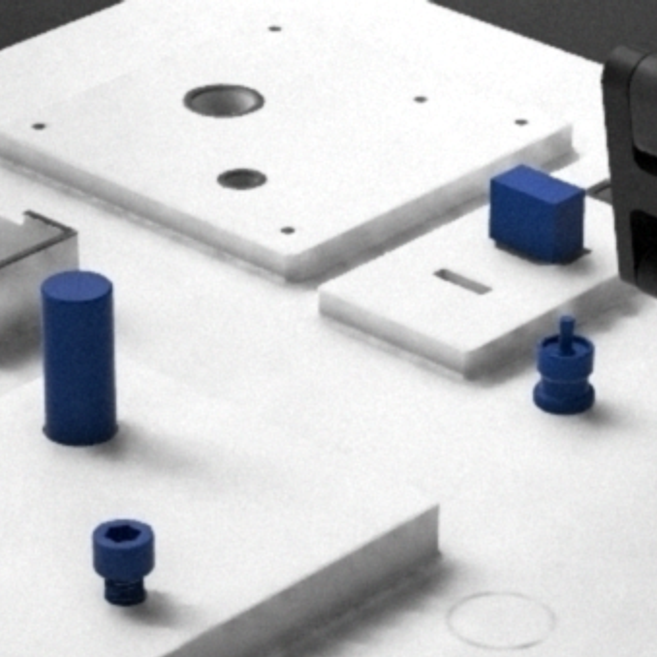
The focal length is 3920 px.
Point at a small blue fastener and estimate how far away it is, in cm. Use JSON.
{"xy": [121, 541], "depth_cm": 81.7}
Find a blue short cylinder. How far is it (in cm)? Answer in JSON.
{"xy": [80, 336], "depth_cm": 86.1}
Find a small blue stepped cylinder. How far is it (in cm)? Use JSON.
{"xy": [570, 394], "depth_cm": 91.9}
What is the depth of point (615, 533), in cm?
87.3
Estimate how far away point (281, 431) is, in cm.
88.2
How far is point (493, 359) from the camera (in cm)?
93.8
